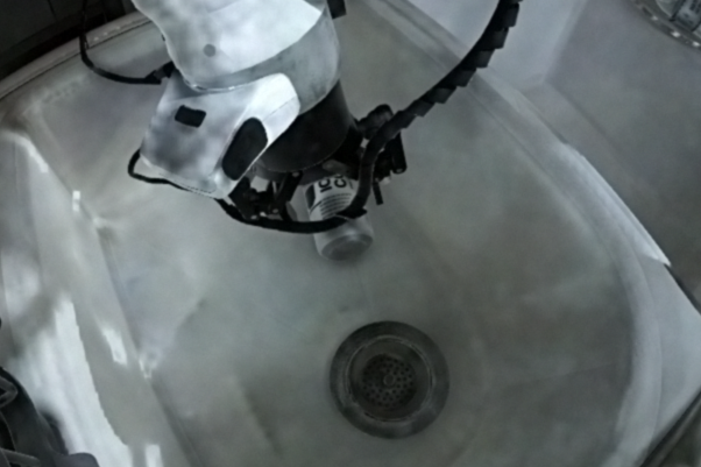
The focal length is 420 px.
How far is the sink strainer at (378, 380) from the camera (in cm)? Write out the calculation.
Physical span ≈ 8.2 cm
Edges: (347, 380), (432, 380)
Span in pixels = 432 - 347 = 85 px
Depth = focal length · physical span / span in pixels = 420 · 8.2 / 85 = 40.5 cm
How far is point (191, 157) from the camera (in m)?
0.183
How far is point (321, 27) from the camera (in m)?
0.180
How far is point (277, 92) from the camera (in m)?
0.184
